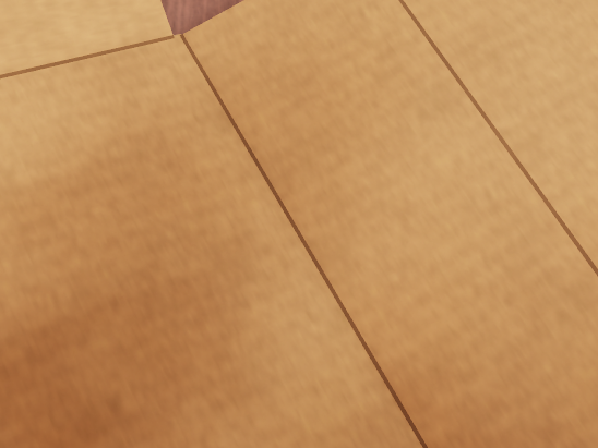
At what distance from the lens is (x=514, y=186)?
217 mm

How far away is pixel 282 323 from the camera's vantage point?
0.209 m

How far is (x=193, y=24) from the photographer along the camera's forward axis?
25.5cm

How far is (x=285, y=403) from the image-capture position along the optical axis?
198 mm

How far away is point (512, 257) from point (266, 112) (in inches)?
2.81

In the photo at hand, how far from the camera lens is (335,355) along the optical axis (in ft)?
0.679

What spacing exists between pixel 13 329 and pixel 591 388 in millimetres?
123

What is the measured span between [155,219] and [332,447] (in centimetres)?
6.6

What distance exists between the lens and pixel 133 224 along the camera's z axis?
21.4 cm

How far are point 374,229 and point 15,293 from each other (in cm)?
8.2

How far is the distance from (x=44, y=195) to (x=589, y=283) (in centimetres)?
12.5

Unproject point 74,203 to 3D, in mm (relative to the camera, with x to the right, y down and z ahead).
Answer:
(-51, -5, 213)

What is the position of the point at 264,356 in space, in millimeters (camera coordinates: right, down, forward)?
(-7, 29, 203)

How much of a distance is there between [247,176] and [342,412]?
63 mm

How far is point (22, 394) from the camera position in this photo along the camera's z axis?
18.7 centimetres

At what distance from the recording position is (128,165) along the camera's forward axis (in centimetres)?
22.2

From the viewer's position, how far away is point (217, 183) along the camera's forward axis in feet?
0.738

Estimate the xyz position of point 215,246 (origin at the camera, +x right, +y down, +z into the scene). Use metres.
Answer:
(-0.019, 0.005, 0.215)
